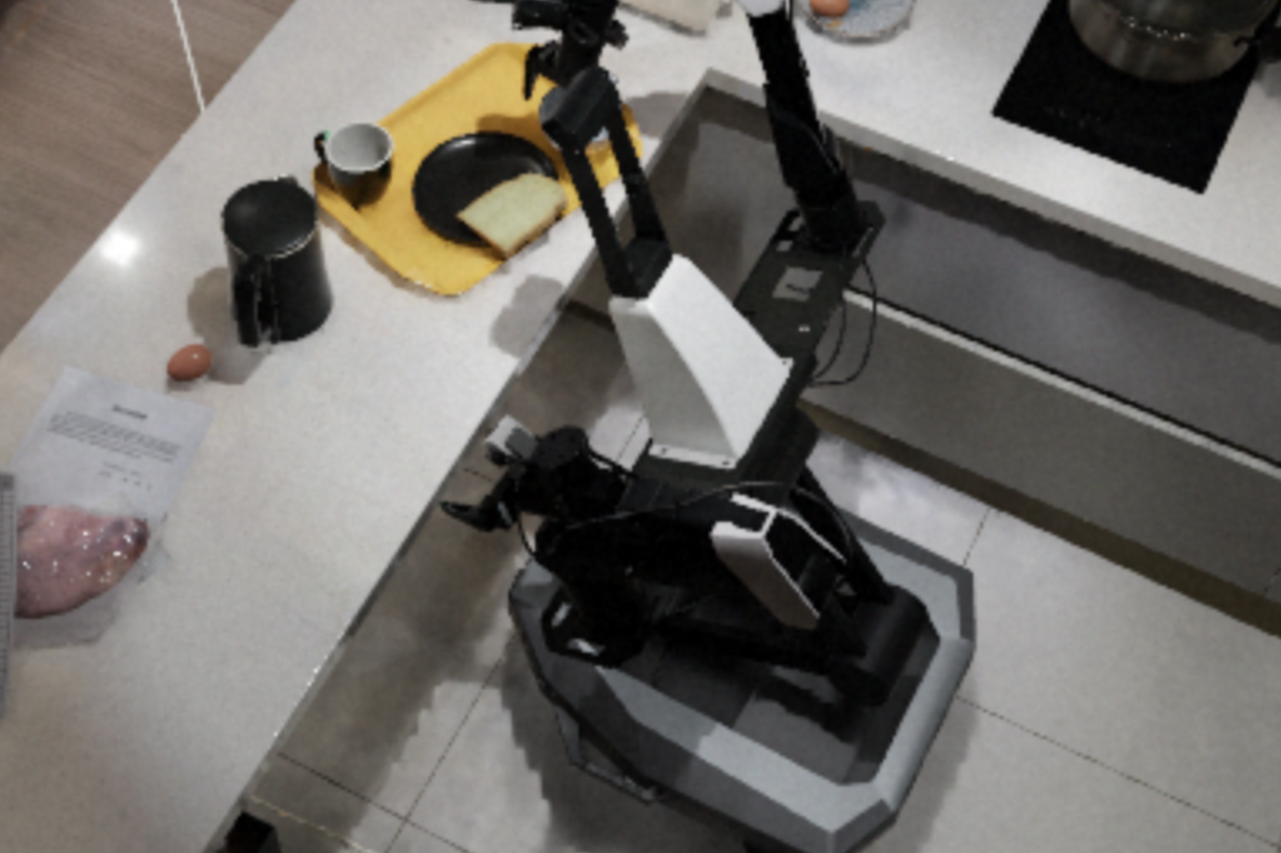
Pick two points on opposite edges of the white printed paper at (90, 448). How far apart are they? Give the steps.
Physical span ≈ 21.1 cm
Opposite edges: (27, 430), (183, 476)
Span in pixels = √((183 - 27)² + (476 - 430)²) = 163 px
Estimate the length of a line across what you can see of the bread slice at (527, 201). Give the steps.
Physical span ≈ 13.7 cm
Opposite edges: (479, 237), (557, 180)
Span in pixels = √((557 - 479)² + (237 - 180)²) = 97 px
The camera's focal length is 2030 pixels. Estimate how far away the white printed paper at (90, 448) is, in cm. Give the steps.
Distance = focal length × physical span / span in pixels = 2030 × 21.1 / 163 = 262.8 cm
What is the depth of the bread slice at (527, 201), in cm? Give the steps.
Distance = focal length × physical span / span in pixels = 2030 × 13.7 / 97 = 286.7 cm
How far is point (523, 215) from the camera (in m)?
2.71
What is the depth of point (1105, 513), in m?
3.28
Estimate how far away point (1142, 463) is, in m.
3.14
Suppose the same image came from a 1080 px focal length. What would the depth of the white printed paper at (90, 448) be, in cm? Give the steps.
Distance = focal length × physical span / span in pixels = 1080 × 21.1 / 163 = 139.8 cm
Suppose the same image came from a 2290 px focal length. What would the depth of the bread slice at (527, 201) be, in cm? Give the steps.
Distance = focal length × physical span / span in pixels = 2290 × 13.7 / 97 = 323.4 cm
